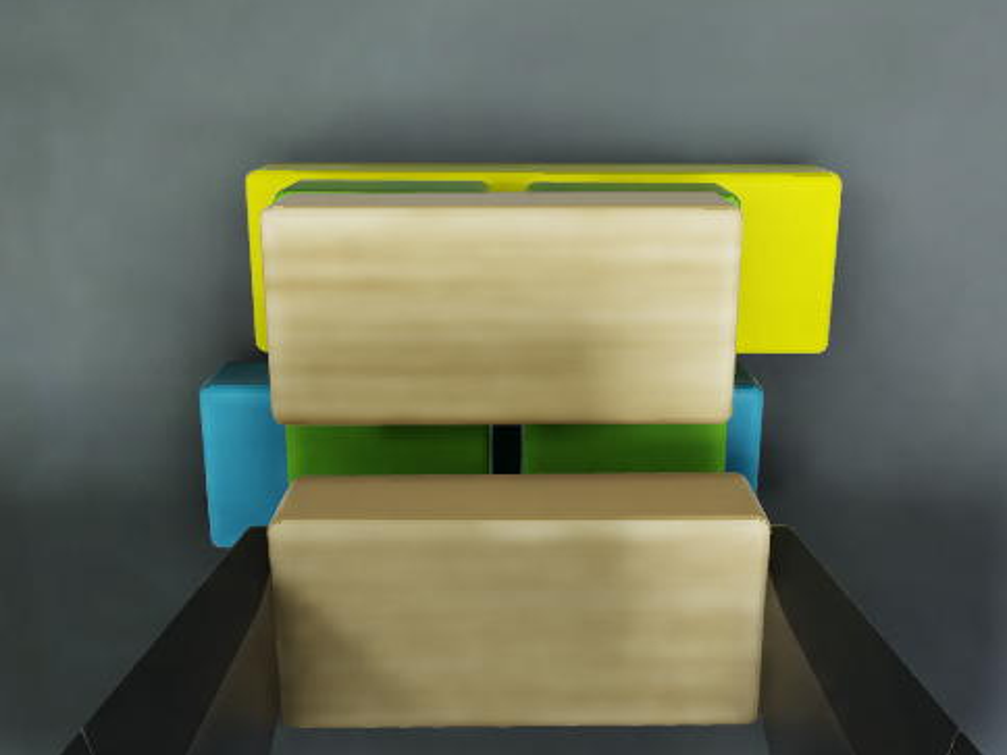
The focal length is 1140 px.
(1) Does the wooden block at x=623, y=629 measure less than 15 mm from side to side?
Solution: No
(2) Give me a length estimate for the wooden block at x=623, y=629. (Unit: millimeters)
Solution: 55 mm
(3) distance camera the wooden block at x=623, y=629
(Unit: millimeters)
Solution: 128 mm
